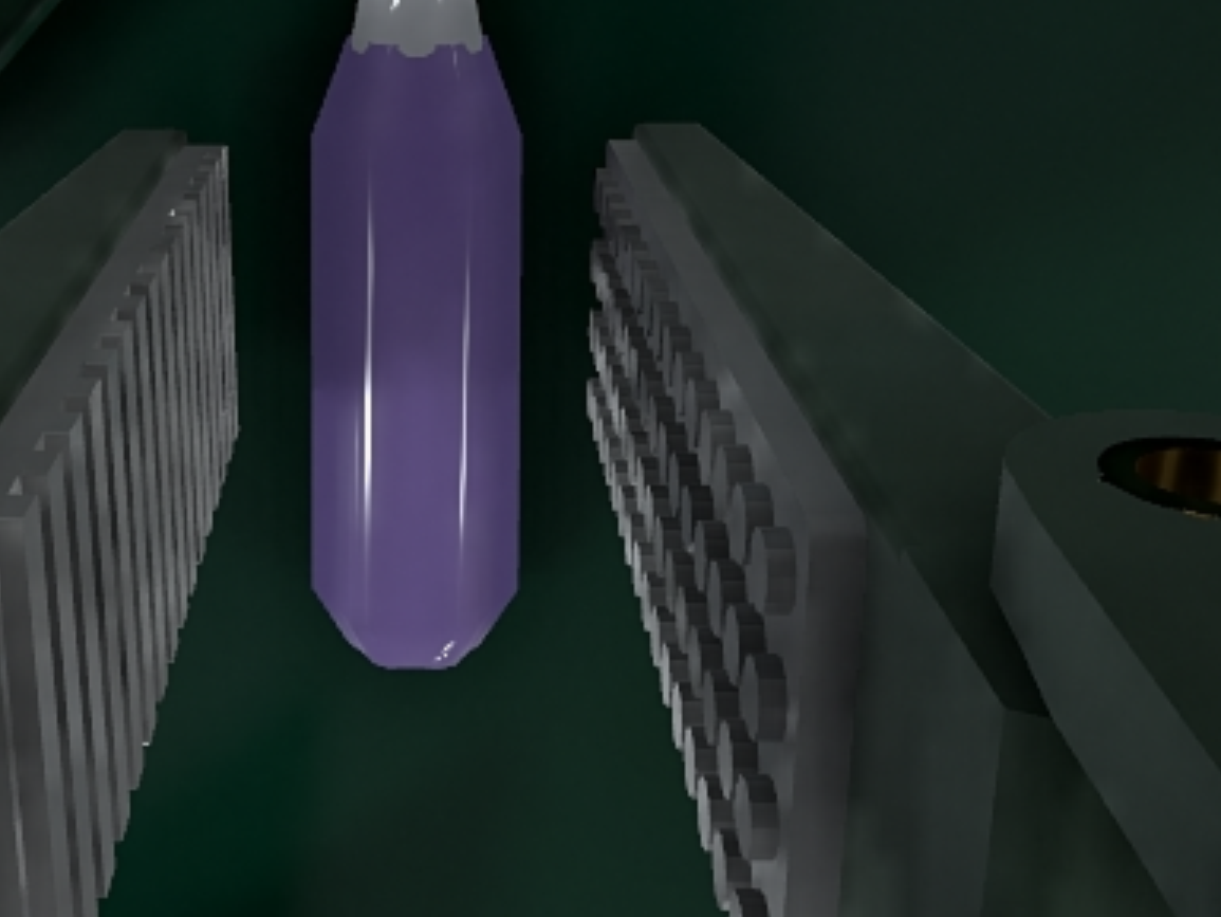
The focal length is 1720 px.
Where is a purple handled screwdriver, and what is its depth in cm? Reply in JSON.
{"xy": [426, 509], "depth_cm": 12.7}
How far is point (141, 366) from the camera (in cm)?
8.5
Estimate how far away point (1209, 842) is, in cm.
3.4
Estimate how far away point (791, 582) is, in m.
0.060
